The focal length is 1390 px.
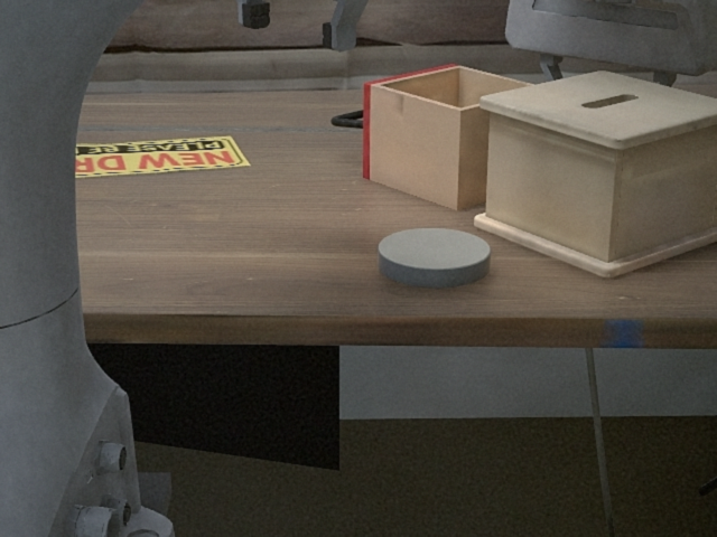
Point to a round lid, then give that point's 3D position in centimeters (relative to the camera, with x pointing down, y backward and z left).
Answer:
(464,251), at (-1.3, -105.9, -8.1)

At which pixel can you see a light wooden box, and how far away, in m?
(630,208), 1.053 m

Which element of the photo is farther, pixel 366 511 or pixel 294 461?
pixel 366 511

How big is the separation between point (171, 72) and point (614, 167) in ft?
2.167

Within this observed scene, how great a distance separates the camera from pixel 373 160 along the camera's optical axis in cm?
125.8

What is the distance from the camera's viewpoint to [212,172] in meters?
1.288

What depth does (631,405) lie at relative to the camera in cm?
268.7

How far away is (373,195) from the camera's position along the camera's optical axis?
1231 millimetres

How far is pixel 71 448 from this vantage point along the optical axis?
630mm

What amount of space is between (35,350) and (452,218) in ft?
1.972

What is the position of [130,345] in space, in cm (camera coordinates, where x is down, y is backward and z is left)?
(10.3, -186.9, 30.6)

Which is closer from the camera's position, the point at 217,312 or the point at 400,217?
the point at 217,312

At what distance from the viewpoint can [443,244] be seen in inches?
42.19

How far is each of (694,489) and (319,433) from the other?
0.843m

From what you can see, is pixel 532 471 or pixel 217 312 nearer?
pixel 217 312

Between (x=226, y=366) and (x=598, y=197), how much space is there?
36.52 inches

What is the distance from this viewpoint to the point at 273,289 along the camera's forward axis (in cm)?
103.0

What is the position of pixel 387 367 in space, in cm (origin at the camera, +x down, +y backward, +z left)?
(18.8, -264.2, -5.4)

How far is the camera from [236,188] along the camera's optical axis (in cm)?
124.6
